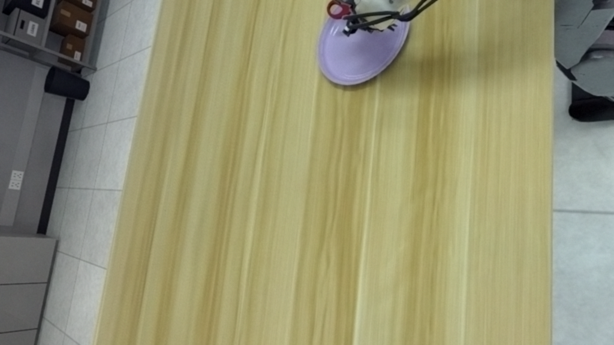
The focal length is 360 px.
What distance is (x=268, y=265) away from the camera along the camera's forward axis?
2.407ft

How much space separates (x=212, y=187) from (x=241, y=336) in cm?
35.4

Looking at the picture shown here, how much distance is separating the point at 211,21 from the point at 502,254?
962 mm

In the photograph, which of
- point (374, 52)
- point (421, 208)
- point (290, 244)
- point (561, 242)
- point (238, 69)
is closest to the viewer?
point (421, 208)

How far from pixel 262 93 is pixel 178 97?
14.66 inches

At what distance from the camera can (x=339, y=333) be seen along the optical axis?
0.605 metres

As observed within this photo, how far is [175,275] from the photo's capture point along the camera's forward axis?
0.926 meters

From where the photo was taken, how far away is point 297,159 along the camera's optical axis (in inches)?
29.07

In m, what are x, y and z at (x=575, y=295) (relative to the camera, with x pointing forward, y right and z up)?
(0.982, 0.735, -0.337)

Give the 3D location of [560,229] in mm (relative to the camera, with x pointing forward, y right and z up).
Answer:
(1031, 727, -163)

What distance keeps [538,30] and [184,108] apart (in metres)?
0.877

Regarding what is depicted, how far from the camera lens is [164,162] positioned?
1066mm

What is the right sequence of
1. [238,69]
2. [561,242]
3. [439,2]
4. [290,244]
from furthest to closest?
[561,242] > [238,69] > [290,244] > [439,2]

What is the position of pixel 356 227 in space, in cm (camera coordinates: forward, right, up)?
(62.3, 8.6, -9.5)

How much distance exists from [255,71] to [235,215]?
353 millimetres

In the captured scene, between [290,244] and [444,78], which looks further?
[290,244]

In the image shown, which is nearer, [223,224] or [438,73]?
[438,73]

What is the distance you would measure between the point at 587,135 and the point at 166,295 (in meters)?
1.249

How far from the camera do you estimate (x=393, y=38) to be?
645 millimetres

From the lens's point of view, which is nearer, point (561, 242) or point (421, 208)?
point (421, 208)

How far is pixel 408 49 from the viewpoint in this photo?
2.050 feet

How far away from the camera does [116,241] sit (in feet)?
3.809

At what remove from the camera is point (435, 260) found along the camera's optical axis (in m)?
0.530
